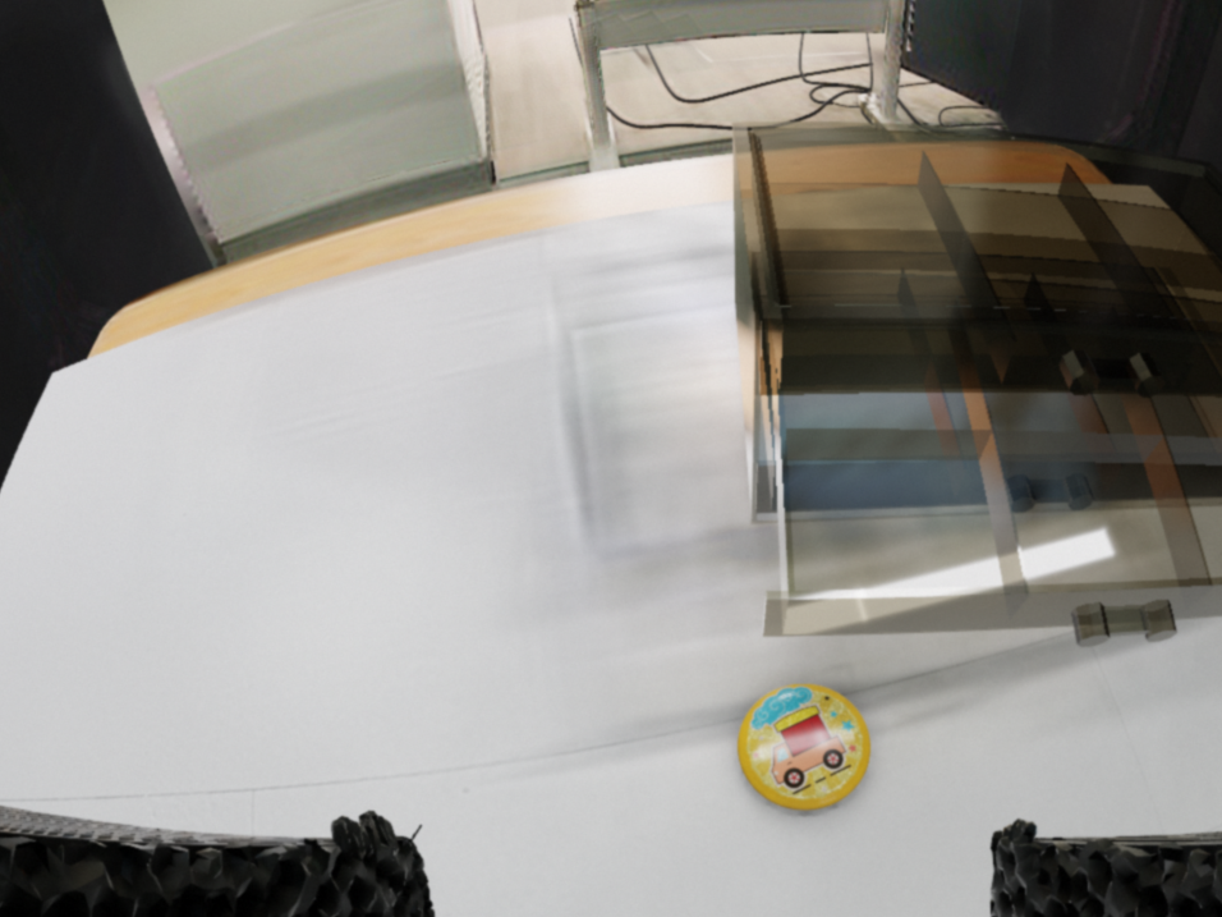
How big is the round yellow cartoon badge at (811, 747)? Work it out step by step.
True span ~ 4.3 cm
Edge pixels: (737, 747), (870, 747)
Span in pixels = 870 - 737 = 133 px
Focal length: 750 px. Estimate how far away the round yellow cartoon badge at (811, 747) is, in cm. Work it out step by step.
Depth = focal length * true span / span in pixels = 750 * 4.3 / 133 = 24.2 cm
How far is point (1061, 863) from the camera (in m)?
0.06
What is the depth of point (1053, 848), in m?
0.07
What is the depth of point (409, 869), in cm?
7.8
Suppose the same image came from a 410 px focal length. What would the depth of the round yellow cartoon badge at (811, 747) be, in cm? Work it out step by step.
Depth = focal length * true span / span in pixels = 410 * 4.3 / 133 = 13.3 cm
